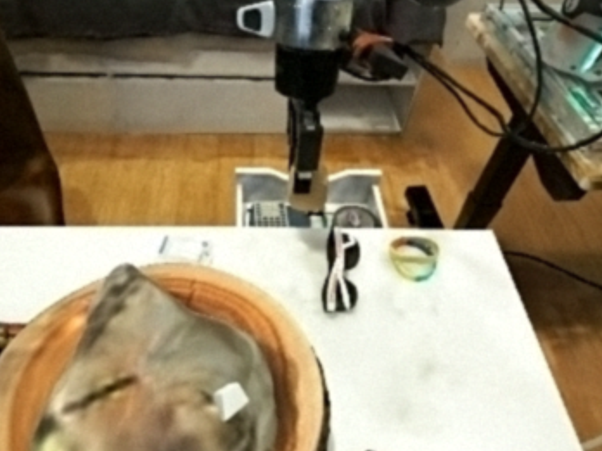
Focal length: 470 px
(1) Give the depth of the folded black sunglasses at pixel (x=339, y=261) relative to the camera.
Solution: Around 64.1 cm.
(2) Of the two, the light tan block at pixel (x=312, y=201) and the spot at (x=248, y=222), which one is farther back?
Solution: The spot at (x=248, y=222) is farther.
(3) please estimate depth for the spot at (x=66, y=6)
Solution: It's about 154.5 cm away.
